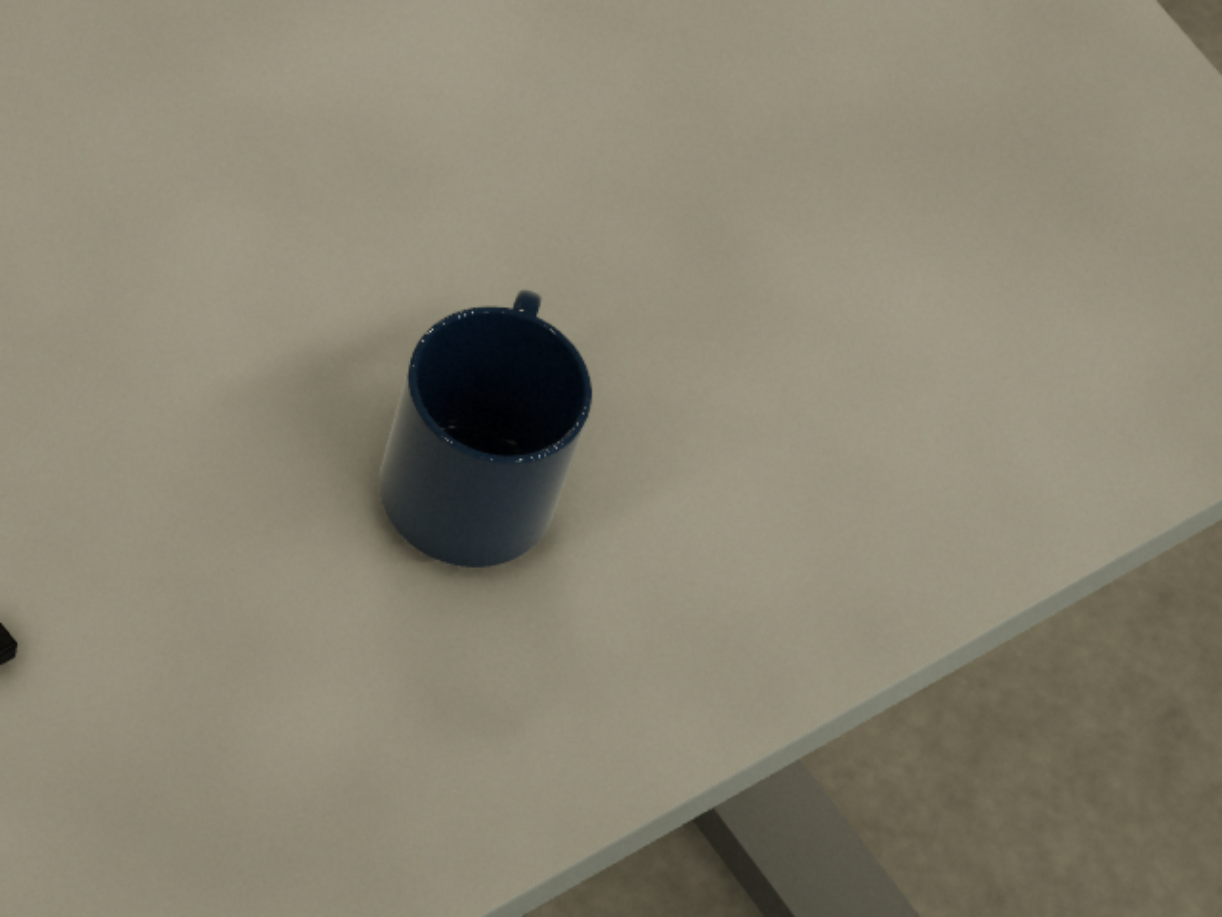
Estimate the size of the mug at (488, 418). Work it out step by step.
Physical size ≈ 12.5 cm
Edge pixels: (441, 561), (531, 290)
Apparent size = √((531 − 441)² + (561 − 290)²) = 286 px
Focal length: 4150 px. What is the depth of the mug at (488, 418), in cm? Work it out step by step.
Distance from the camera = focal length × physical size / apparent size = 4150 × 12.5 / 286 = 181.4 cm
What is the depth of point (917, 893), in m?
2.626
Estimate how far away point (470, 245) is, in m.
1.934
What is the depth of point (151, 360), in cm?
186.7
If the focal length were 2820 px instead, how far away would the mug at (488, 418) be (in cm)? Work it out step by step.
Distance from the camera = focal length × physical size / apparent size = 2820 × 12.5 / 286 = 123.3 cm
